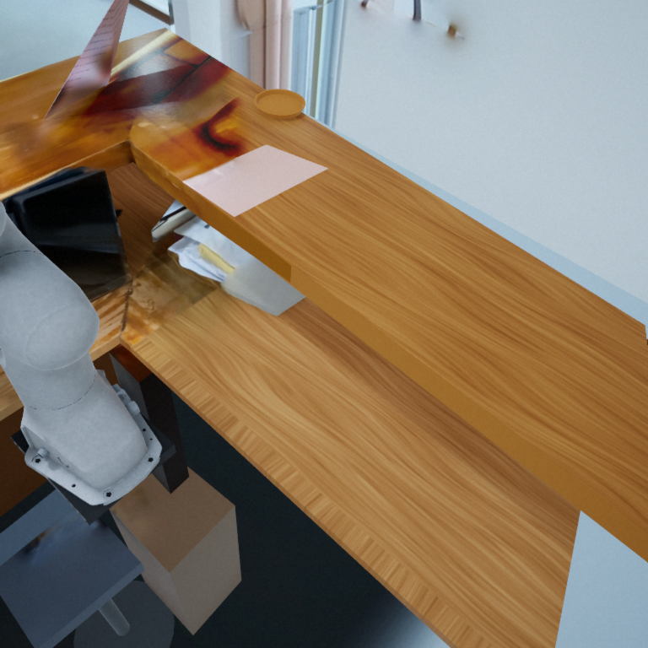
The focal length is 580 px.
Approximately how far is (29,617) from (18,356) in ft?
2.596

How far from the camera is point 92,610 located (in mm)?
1218

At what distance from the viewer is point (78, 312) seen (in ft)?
2.172

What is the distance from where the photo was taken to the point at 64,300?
2.152 feet

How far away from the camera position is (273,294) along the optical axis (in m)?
1.207

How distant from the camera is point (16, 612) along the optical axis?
1.175 meters

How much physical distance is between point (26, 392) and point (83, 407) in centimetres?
8.5

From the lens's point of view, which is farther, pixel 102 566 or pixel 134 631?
pixel 134 631

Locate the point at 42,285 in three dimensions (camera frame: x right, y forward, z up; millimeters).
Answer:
(-319, 657, 44)

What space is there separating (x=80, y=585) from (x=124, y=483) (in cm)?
47.7

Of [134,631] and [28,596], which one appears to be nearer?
[28,596]

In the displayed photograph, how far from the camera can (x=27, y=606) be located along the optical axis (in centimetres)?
118.4

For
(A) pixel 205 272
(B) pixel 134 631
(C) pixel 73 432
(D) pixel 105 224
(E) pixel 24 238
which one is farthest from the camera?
(B) pixel 134 631

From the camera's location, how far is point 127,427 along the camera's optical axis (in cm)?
89.9

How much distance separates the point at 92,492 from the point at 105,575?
45.3 centimetres

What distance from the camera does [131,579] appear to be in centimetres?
126.9

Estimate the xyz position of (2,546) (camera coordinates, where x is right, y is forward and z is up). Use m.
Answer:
(-0.696, 1.256, -0.482)
